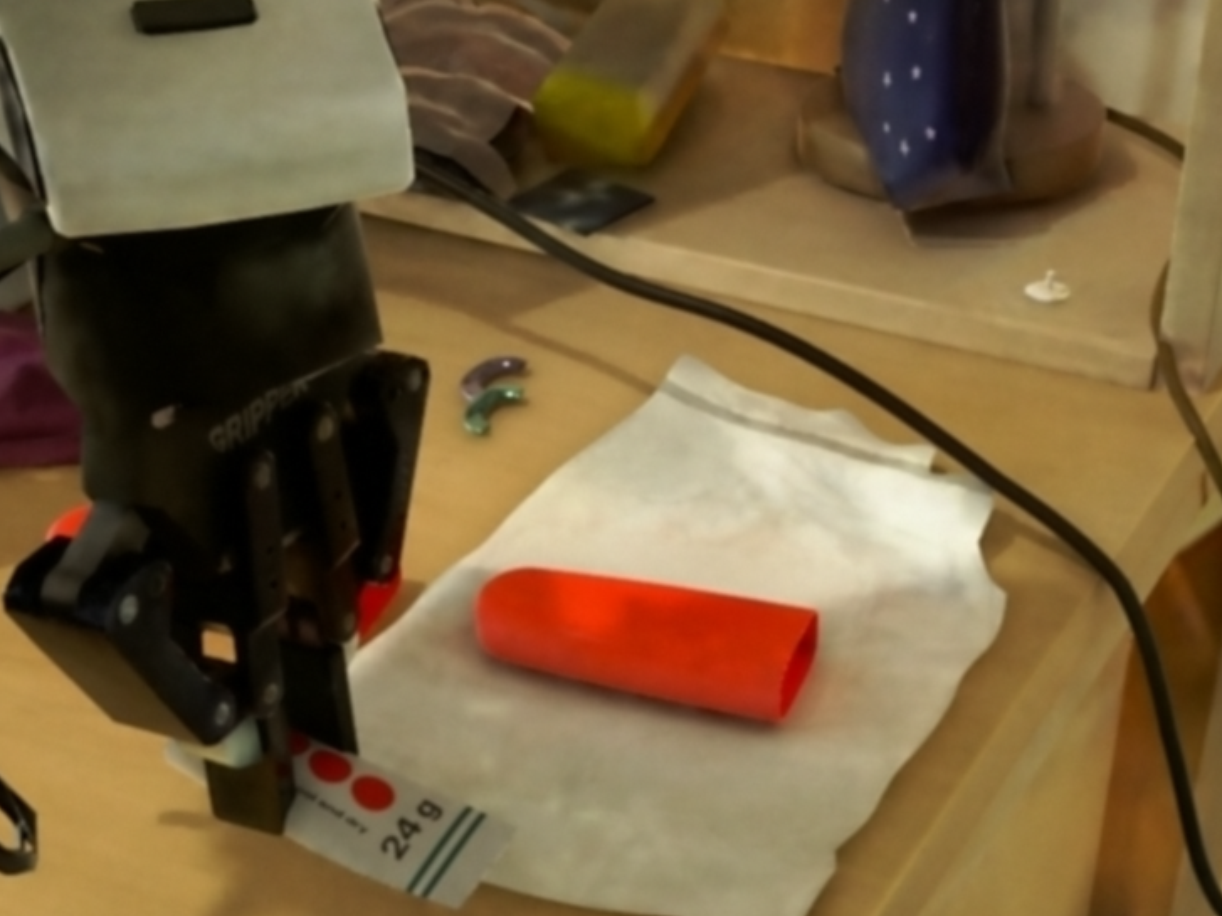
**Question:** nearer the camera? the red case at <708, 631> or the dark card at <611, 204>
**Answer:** the red case

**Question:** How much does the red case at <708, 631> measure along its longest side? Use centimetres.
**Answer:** 10.6 centimeters

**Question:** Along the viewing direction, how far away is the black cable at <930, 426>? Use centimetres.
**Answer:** 67.9 centimeters

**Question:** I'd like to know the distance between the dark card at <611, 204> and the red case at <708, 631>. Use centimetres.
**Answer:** 33.6 centimeters

